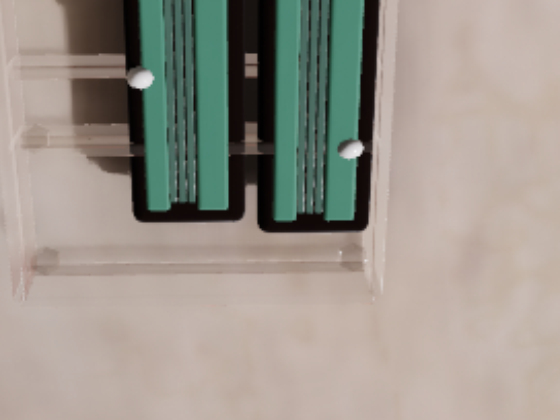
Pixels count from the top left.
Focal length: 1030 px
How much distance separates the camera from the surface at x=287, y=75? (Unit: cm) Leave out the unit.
10.6
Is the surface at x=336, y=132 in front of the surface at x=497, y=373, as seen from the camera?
yes
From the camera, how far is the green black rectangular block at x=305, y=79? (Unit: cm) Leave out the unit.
10.7
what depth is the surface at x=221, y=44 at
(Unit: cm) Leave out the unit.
10.5
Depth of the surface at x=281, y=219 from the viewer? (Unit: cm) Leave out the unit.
11.3
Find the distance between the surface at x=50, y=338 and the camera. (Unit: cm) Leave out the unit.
12.7
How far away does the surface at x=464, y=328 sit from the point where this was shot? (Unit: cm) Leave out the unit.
13.0
